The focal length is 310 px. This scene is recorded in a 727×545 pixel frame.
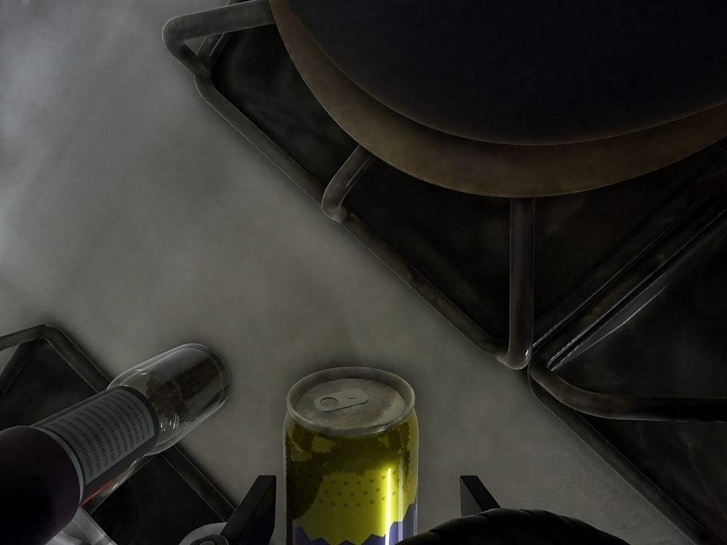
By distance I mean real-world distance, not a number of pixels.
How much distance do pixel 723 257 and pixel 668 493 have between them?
0.112 metres

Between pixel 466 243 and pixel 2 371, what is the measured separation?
0.299 metres

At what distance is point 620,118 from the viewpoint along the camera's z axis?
59mm

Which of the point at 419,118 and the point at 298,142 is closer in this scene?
the point at 419,118

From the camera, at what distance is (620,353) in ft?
0.507

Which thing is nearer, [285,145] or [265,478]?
[265,478]

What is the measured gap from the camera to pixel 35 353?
8.02 inches

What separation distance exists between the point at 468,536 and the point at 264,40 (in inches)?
8.43

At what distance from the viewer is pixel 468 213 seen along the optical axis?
0.516 feet

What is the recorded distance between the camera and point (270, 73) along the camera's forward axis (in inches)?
6.59

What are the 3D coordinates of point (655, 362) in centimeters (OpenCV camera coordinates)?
(14.3, 4.4, 15.2)

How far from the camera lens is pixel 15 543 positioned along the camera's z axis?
8.3 centimetres

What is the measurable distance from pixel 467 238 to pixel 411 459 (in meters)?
0.103

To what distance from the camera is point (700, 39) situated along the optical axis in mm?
35

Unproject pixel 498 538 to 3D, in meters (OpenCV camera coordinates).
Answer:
(0.029, 0.057, 0.067)

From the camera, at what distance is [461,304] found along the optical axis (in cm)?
15.0

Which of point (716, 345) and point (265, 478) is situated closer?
point (265, 478)

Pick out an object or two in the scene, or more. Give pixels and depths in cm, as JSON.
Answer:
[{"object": "spice jar", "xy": [170, 382], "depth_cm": 14.2}, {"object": "burner grate", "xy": [543, 383], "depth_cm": 13.3}]
